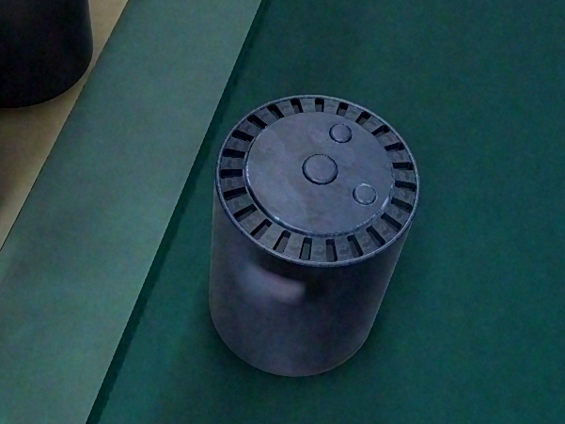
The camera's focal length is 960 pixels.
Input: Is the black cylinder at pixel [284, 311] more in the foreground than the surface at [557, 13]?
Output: yep
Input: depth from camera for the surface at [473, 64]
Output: 42.0 cm
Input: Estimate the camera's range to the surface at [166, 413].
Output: 32.5 cm
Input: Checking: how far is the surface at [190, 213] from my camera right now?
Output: 36.7 cm
